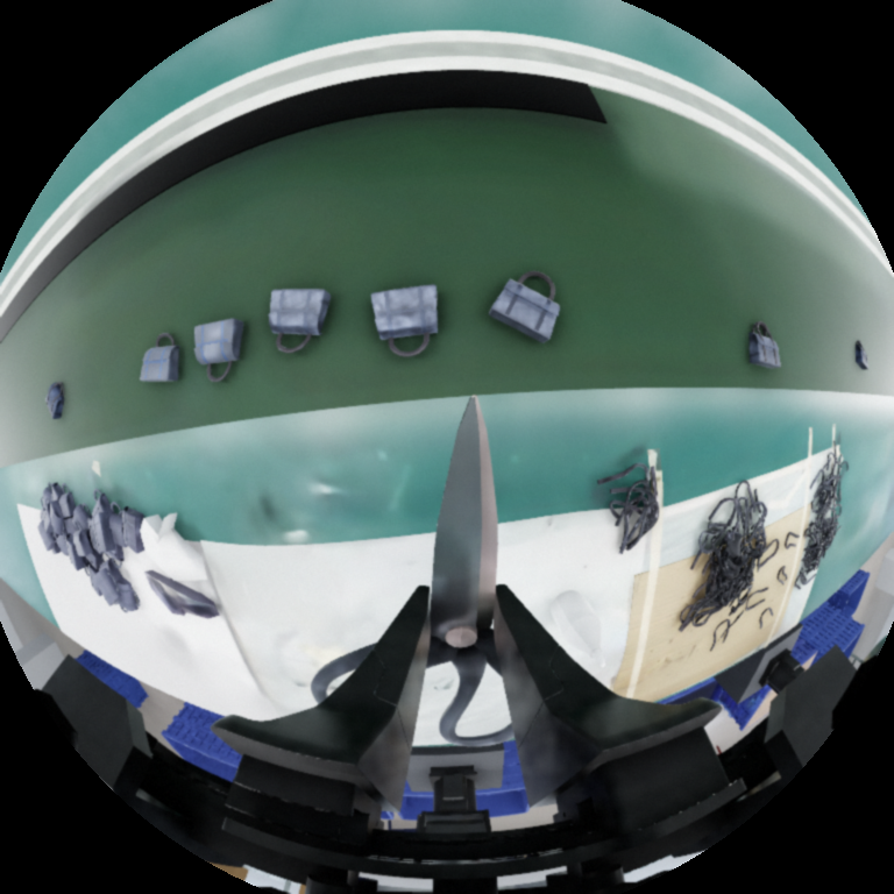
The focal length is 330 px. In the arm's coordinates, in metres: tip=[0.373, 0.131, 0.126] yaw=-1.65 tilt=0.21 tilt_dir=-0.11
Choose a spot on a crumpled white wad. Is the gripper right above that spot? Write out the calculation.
Crumpled white wad: at (165, 538)
Going straight down, the gripper lands at: (450, 492)
Offset right in the image ≈ -0.280 m
Offset up in the image ≈ -0.055 m
Image right, in the arm's axes = (cos(yaw), sin(yaw)) = (cos(-1.65), sin(-1.65)) = (-0.079, -0.997)
Image up, in the arm's axes = (-sin(yaw), cos(yaw)) = (0.997, -0.079)
Move = offset right × image right + offset up × image up = -0.280 × (-0.079, -0.997) + (-0.055) × (0.997, -0.079) = (-0.033, 0.284) m
New position = tip + move = (0.373, 0.131) + (-0.033, 0.284) = (0.340, 0.415) m
Length of the move = √((-0.033)² + 0.284²) = 0.286 m
Lined up (within 0.02 m)? 0.286 ≥ 0.02, so no
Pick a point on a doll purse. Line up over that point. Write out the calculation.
Doll purse: at (412, 320)
Going straight down, the gripper lands at: (450, 492)
Offset right in the image ≈ -0.026 m
Offset up in the image ≈ 0.122 m
Image right, in the arm's axes = (cos(yaw), sin(yaw)) = (cos(-1.65), sin(-1.65)) = (-0.079, -0.997)
Image up, in the arm's axes = (-sin(yaw), cos(yaw)) = (0.997, -0.079)
Move = offset right × image right + offset up × image up = -0.026 × (-0.079, -0.997) + 0.122 × (0.997, -0.079) = (0.124, 0.016) m
New position = tip + move = (0.373, 0.131) + (0.124, 0.016) = (0.497, 0.147) m
Length of the move = √(0.124² + 0.016²) = 0.125 m
Lined up before moving (within 0.02 m)? 0.125 ≥ 0.02, so no
